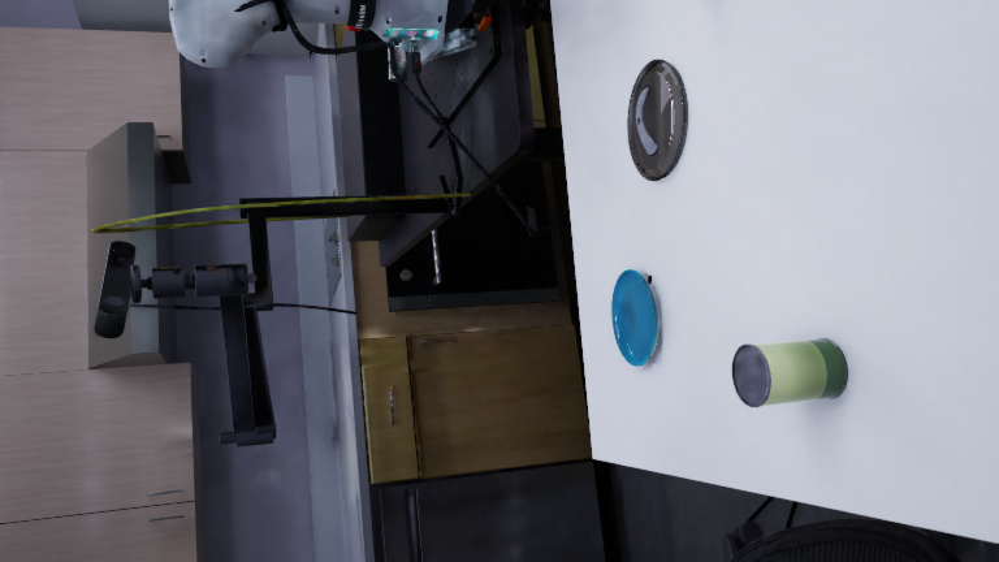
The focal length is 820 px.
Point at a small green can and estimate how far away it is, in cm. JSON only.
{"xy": [766, 385], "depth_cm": 53.0}
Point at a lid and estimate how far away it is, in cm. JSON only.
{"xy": [649, 109], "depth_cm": 76.9}
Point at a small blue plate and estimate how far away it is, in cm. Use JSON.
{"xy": [639, 315], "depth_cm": 83.3}
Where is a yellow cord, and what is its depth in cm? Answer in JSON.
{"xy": [120, 223], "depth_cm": 118.7}
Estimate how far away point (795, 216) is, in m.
0.591
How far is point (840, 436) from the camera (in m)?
0.556
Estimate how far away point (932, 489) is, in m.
0.482
